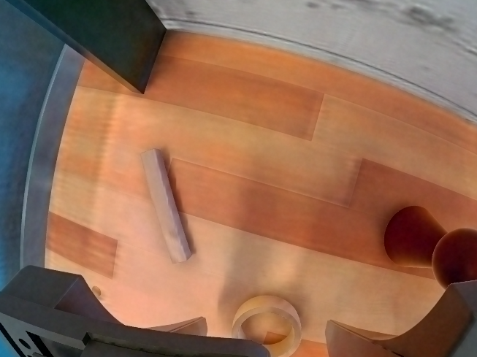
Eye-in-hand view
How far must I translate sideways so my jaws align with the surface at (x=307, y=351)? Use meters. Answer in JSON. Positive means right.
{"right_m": 0.027}

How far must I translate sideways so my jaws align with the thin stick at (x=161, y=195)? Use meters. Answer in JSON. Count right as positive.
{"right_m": -0.059}

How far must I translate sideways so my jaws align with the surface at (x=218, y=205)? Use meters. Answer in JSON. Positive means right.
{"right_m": -0.029}

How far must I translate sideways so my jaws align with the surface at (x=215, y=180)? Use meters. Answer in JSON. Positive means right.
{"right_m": -0.030}

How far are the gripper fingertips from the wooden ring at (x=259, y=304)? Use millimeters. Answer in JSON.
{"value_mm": 13}

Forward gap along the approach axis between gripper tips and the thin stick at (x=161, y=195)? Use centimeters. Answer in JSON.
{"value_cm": 3.2}

